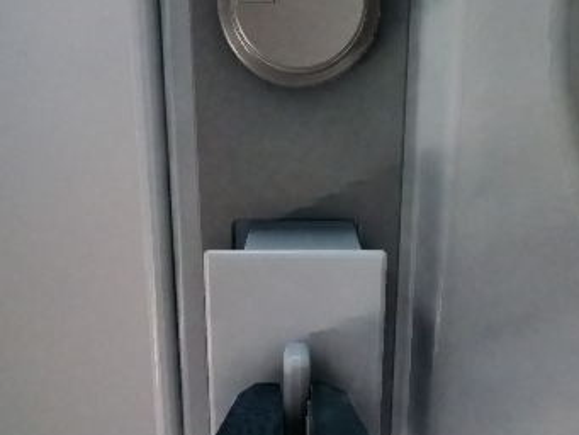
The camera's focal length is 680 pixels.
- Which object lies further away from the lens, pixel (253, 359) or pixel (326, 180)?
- pixel (326, 180)
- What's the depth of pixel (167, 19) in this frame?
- 0.221 m
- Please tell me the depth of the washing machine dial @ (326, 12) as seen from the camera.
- 0.198 m
